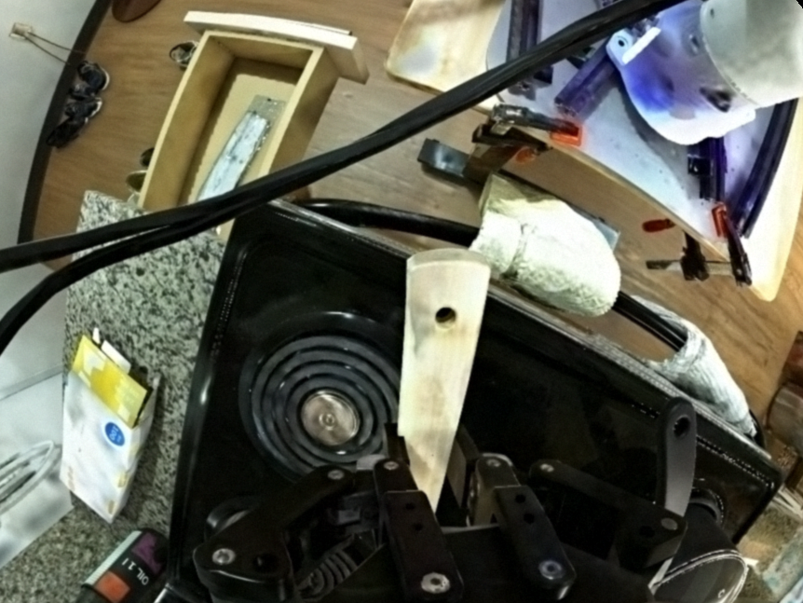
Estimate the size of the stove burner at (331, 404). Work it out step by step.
Actual span ≈ 12.1 cm
Edges: (274, 354), (378, 446)
Span in pixels = √((378 − 274)² + (446 − 354)²) = 139 px
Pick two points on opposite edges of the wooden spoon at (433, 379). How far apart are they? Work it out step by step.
Actual span ≈ 2.5 cm
Edges: (401, 378), (468, 382)
Span in pixels = √((468 − 401)² + (382 − 378)²) = 67 px
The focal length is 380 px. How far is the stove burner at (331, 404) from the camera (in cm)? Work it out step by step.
Distance = focal length × actual span / span in pixels = 380 × 12.1 / 139 = 33.1 cm
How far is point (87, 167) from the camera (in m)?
1.278
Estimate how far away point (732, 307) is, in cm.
98.7
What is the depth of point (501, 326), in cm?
28.7
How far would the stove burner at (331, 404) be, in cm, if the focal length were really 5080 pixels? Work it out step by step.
Distance = focal length × actual span / span in pixels = 5080 × 12.1 / 139 = 442.2 cm
